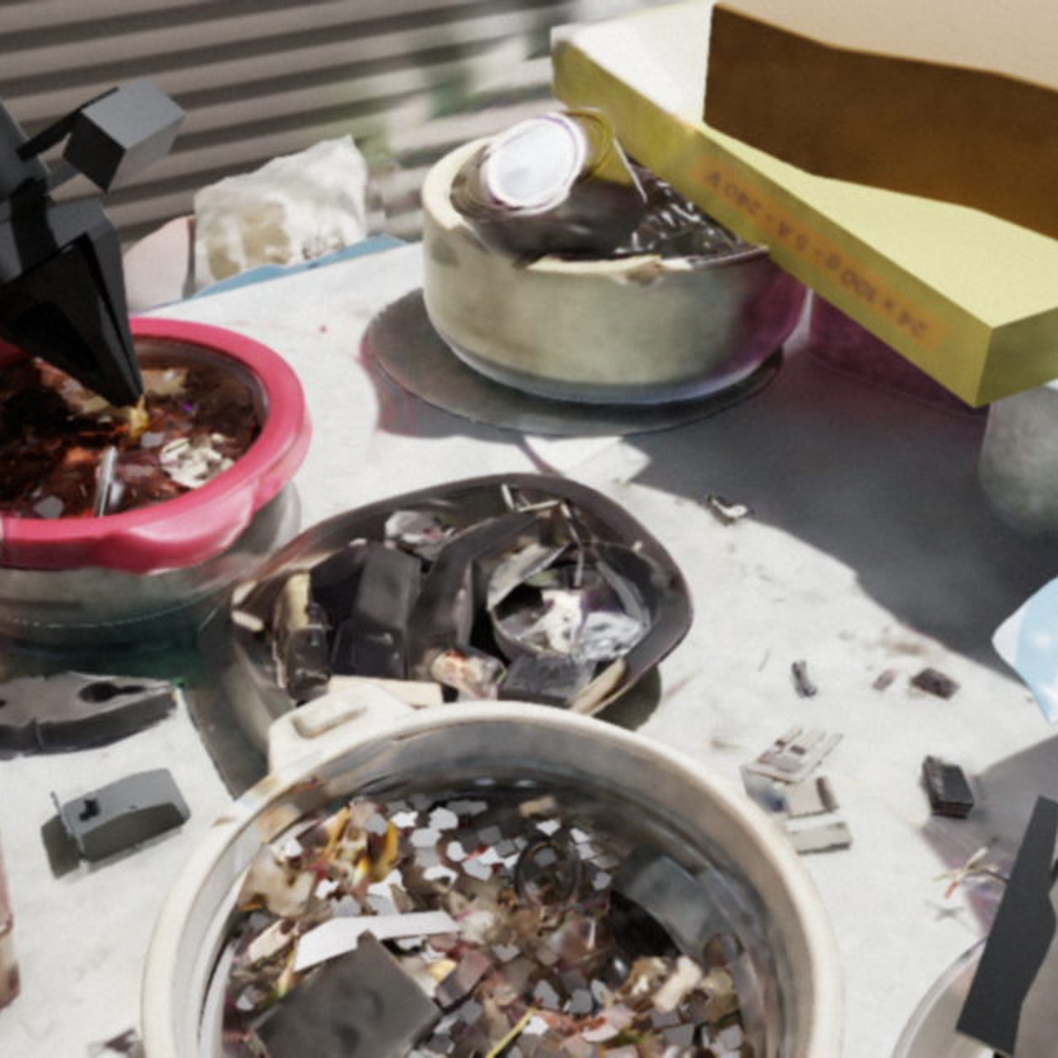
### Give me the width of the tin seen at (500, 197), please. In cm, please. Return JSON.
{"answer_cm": 8.8}

